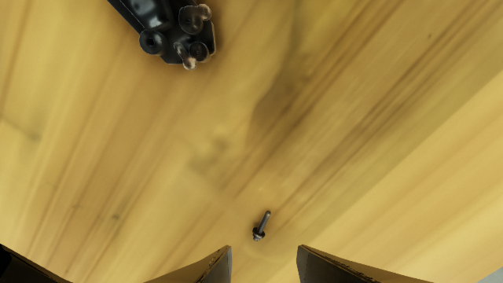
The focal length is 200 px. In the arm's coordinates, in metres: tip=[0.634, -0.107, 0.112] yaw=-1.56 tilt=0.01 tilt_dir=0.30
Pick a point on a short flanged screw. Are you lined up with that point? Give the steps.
Short flanged screw: pixel (258, 236)
Spot straight below the gripper: (260, 184)
Error right in the image ≈ 0.000 m
Error up in the image ≈ -0.039 m
Image right, in the arm's axes = (cos(yaw), sin(yaw)) = (cos(-1.56), sin(-1.56)) = (0.011, -1.000)
Image up, in the arm's axes = (-sin(yaw), cos(yaw)) = (1.000, 0.011)
Move = error right × image right + error up × image up = 0.000 × (0.011, -1.000) + (-0.039) × (1.000, 0.011) = (-0.039, 0.000) m
Target = tip + move = (0.634, -0.107) + (-0.039, 0.000) = (0.595, -0.107) m
Length of the move = √((-0.039)² + 0.000²) = 0.039 m
Lined up (within 0.02 m)? 0.039 ≥ 0.02, so no
